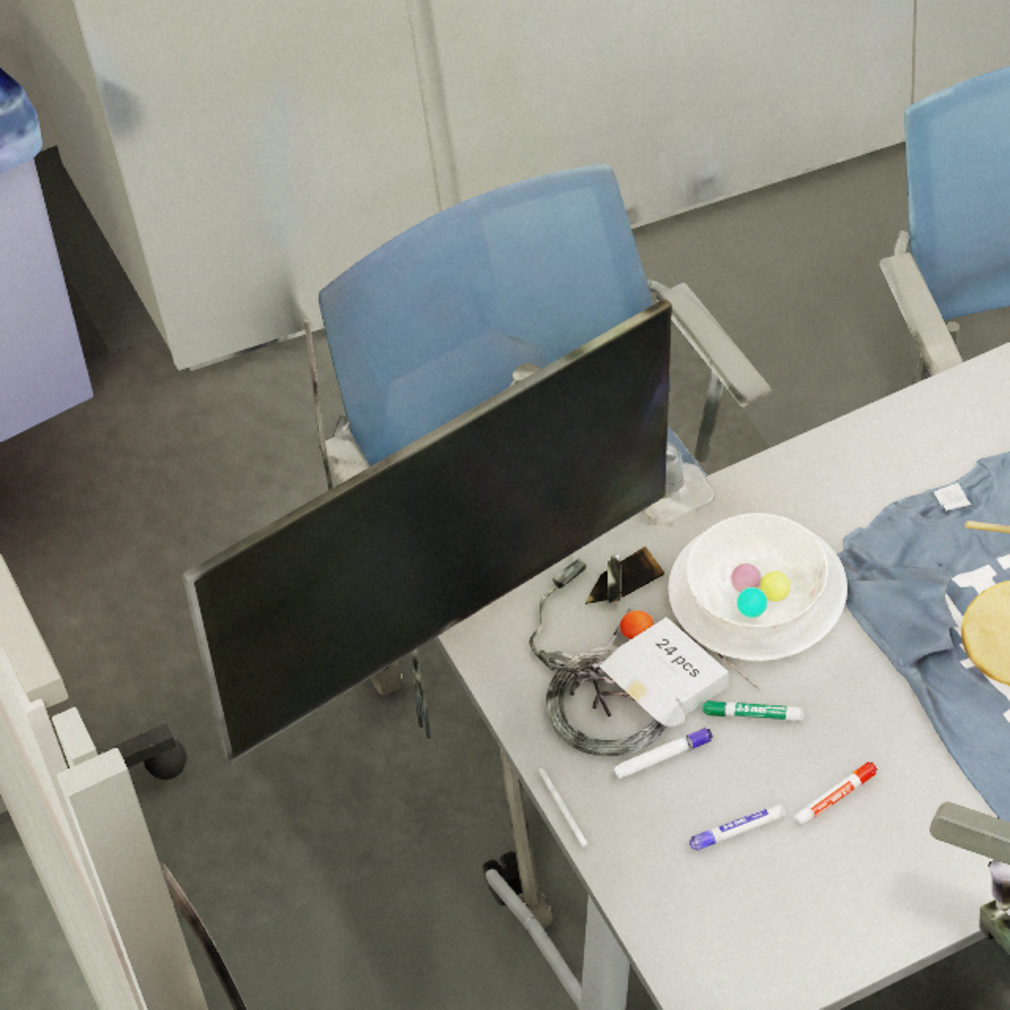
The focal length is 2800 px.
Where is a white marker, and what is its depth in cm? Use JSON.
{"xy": [666, 750], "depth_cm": 345.2}
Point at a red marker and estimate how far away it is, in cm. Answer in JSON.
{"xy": [830, 797], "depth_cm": 339.0}
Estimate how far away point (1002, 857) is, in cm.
285.4
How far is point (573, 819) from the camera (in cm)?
341.3
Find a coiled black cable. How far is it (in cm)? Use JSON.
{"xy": [556, 704], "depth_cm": 351.6}
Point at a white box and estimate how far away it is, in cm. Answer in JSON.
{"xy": [687, 671], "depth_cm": 350.4}
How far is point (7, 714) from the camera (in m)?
2.548
